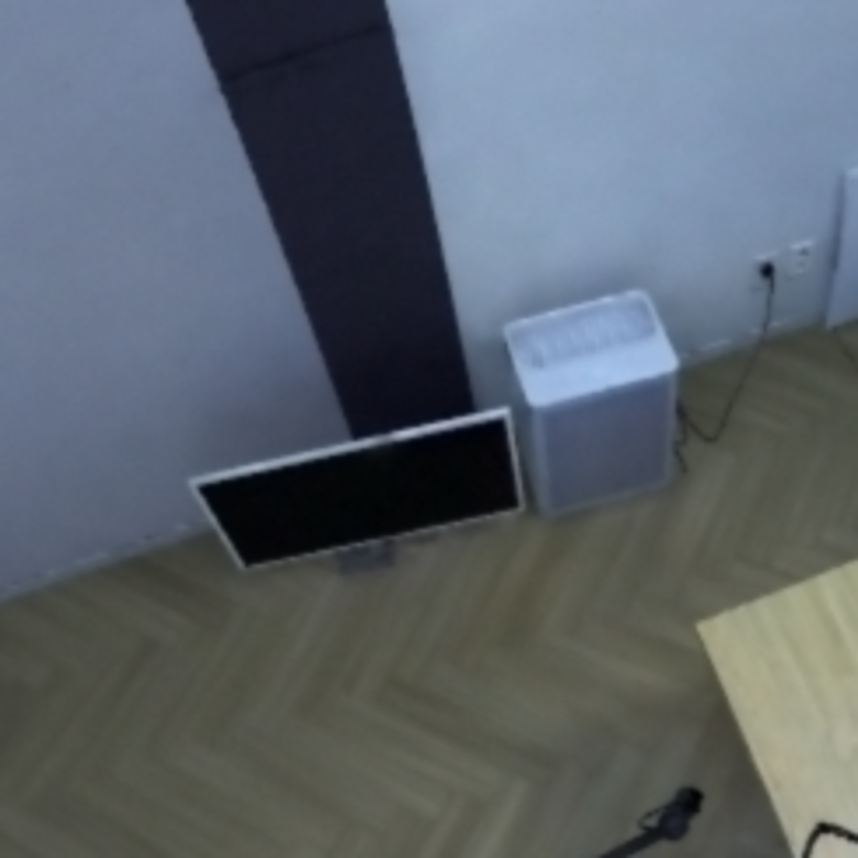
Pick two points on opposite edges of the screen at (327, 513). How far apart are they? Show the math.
Real size ≈ 71.5 cm
Opposite edges: (220, 537), (518, 471)
Apparent size = √((518 - 220)² + (537 - 471)²) = 305 px
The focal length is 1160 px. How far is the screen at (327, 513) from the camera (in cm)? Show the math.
Distance = focal length · real size / apparent size = 1160 · 71.5 / 305 = 271.9 cm
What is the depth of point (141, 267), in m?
2.291
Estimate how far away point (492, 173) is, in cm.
229.6
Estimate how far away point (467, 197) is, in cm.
234.0
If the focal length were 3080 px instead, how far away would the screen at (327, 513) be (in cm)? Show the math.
Distance = focal length · real size / apparent size = 3080 · 71.5 / 305 = 722.0 cm
